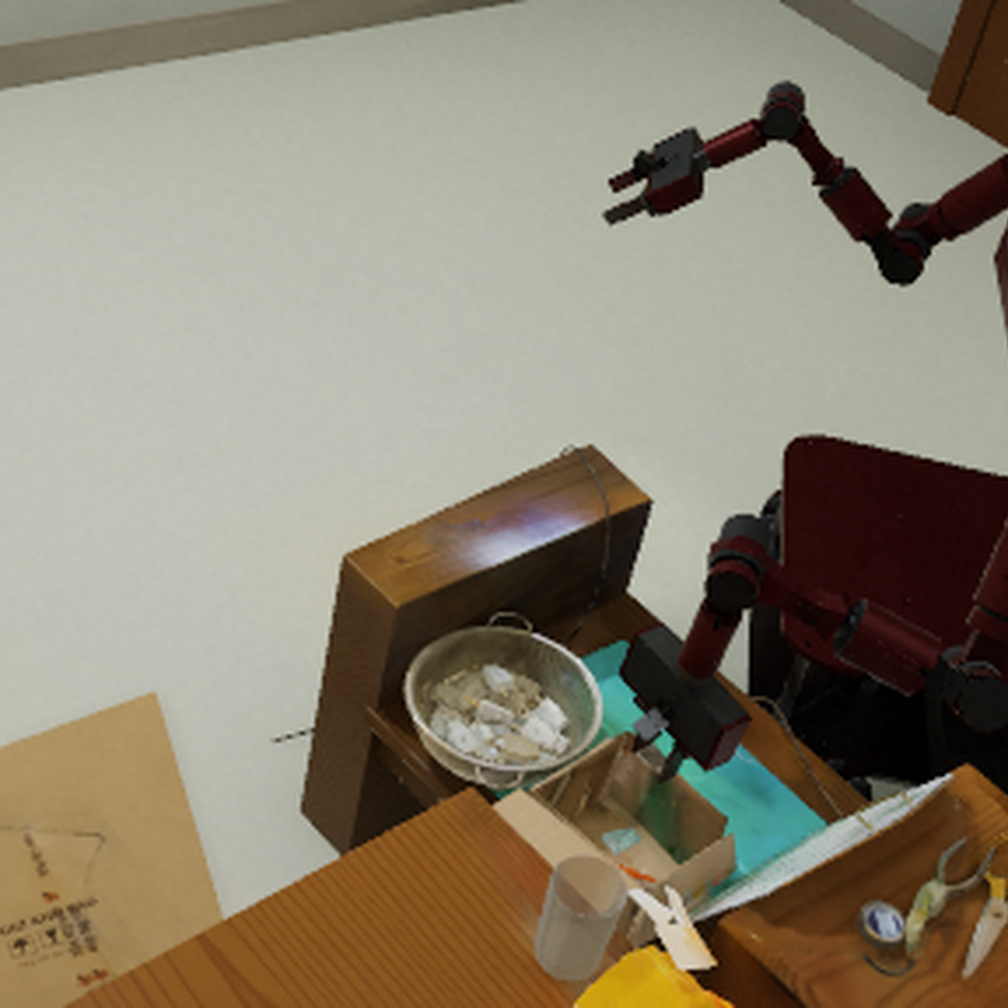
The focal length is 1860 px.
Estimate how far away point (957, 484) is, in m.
2.893
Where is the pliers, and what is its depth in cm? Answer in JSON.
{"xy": [929, 894], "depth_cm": 202.0}
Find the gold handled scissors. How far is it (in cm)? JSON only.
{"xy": [988, 918], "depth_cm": 201.8}
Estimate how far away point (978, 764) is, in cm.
259.6
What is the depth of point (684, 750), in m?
2.096
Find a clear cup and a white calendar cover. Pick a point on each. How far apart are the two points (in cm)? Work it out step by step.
Clear cup: at (575, 943), depth ≈ 180.9 cm
White calendar cover: at (831, 848), depth ≈ 203.3 cm
Gap across the image ≈ 28.9 cm
Depth gap = 203.3 - 180.9 = 22.4 cm
Straight-line distance = √(gap across the image² + depth gap²) = √(28.9² + 22.4²) = 36.6 cm
